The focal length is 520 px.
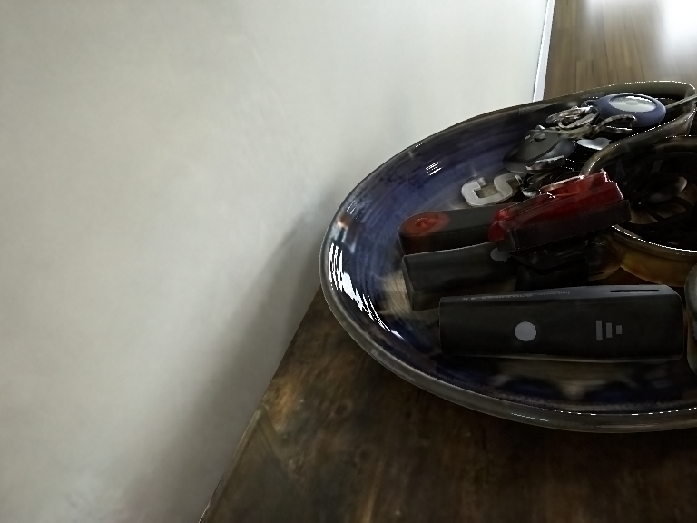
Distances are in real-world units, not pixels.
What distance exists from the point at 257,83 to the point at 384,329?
0.160 meters

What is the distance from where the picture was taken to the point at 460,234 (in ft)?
0.996

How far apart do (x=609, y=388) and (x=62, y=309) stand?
226 mm

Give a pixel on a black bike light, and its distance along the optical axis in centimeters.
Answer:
[539,315], 23.1 centimeters

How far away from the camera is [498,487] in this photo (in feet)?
0.733

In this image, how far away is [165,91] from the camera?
236mm

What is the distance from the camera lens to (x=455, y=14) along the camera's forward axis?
792 mm

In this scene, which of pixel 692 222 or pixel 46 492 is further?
pixel 692 222

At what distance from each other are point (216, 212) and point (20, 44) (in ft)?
0.369

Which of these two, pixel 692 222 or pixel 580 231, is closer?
pixel 580 231

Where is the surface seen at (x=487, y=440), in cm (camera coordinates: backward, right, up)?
(-24.1, 6.5, -8.3)

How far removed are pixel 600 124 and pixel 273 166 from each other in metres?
0.194

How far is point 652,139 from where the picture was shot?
0.306m

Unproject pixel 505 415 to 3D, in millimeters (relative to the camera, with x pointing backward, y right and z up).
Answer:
(-200, 60, -59)

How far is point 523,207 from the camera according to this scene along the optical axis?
0.789 ft

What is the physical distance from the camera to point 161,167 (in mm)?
233

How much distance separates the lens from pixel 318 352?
1.037 feet

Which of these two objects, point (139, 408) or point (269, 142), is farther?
point (269, 142)
